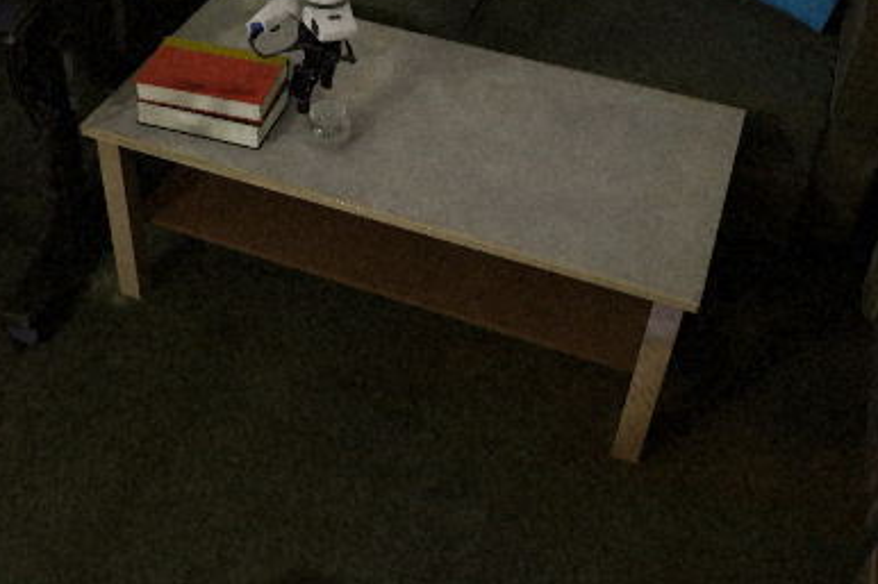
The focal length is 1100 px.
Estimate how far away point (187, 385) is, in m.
2.106
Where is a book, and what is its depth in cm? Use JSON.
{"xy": [185, 117], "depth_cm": 196.8}
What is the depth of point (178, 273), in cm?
234.0
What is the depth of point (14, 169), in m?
2.607
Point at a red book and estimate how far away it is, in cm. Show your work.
Location: (171, 85)
Endpoints: (145, 65), (279, 91)
Span in pixels = √((279 − 145)² + (91 − 65)²) = 136 px
Physical span ≈ 24.9 cm
Distance from the camera = focal length × physical span ÷ span in pixels = 1100 × 24.9 ÷ 136 = 201.4 cm
